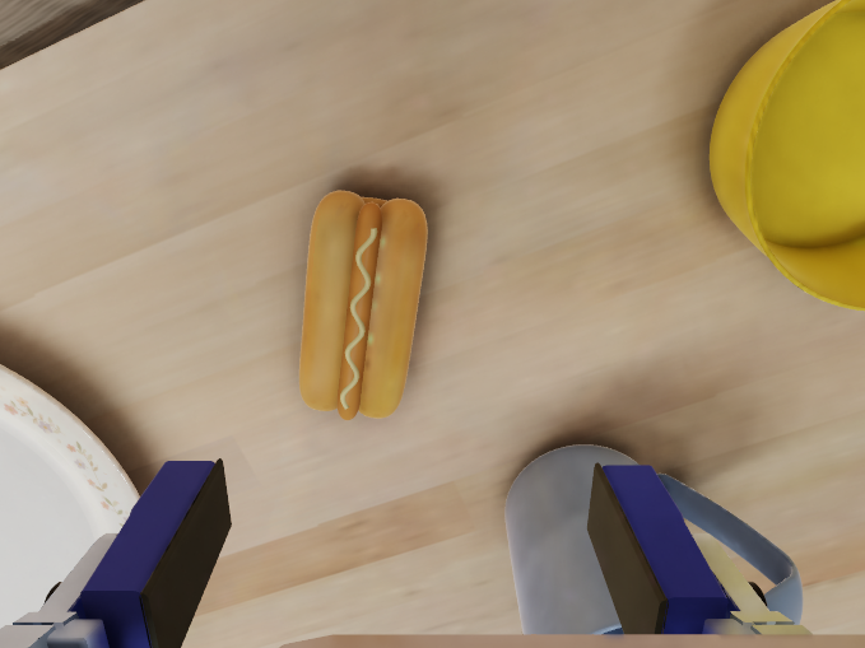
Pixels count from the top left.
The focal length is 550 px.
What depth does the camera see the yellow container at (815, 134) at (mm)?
229
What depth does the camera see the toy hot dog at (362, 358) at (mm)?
240
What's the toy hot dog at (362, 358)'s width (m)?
0.048
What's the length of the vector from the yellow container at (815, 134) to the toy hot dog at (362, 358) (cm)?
21.3
